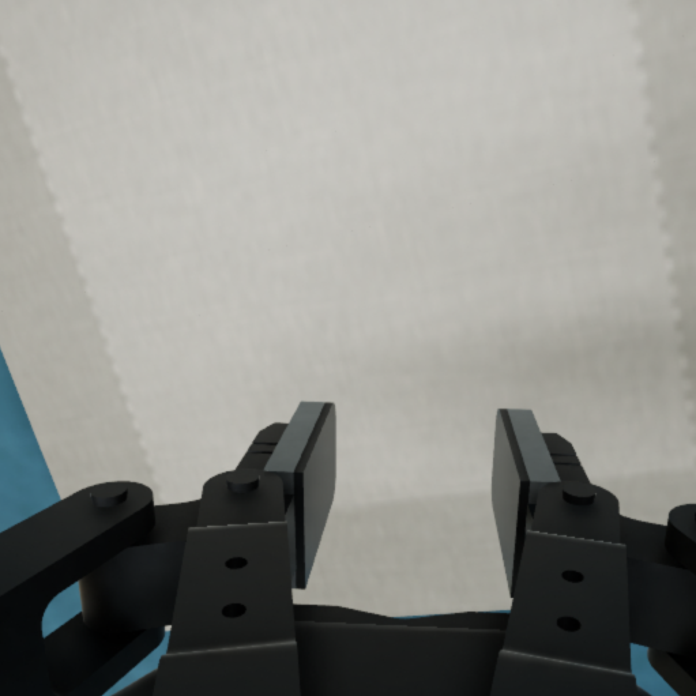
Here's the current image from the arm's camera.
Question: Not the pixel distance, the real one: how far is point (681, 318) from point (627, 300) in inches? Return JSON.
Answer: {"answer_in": 0.7}

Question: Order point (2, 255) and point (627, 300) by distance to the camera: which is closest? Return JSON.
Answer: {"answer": "point (627, 300)"}

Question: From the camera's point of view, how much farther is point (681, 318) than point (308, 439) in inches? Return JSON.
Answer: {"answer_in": 3.4}

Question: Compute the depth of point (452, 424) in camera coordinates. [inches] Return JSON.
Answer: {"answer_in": 10.1}

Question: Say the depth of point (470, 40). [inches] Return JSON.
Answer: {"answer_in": 8.7}

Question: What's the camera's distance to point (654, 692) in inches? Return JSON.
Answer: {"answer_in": 10.4}

